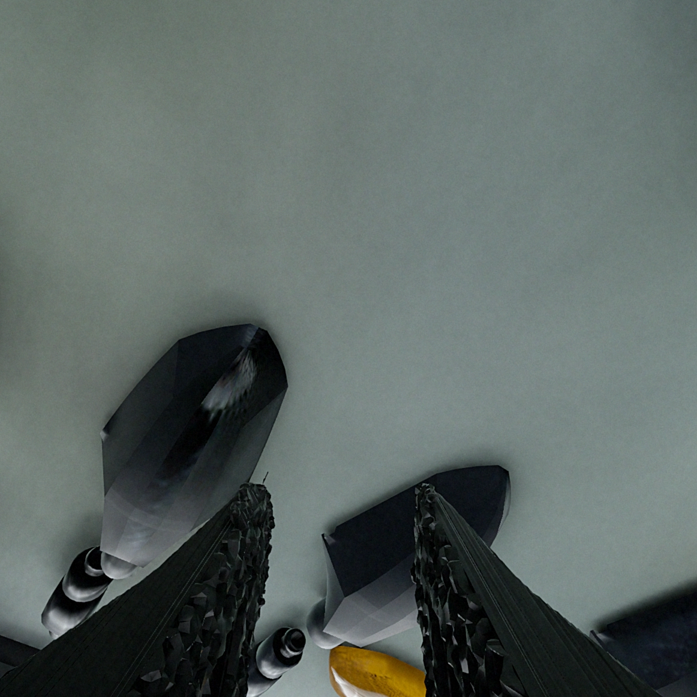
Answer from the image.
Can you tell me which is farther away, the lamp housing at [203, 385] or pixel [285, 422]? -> Pixel [285, 422], it's more distant.
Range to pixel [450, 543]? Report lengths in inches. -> The depth is 2.8 inches.
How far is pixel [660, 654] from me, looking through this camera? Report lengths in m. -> Roughly 0.158 metres from the viewpoint.
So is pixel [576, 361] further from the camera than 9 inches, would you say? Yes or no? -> no
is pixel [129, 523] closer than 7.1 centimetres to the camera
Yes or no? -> no
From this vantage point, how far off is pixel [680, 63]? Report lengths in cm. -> Roughly 7.9 centimetres.
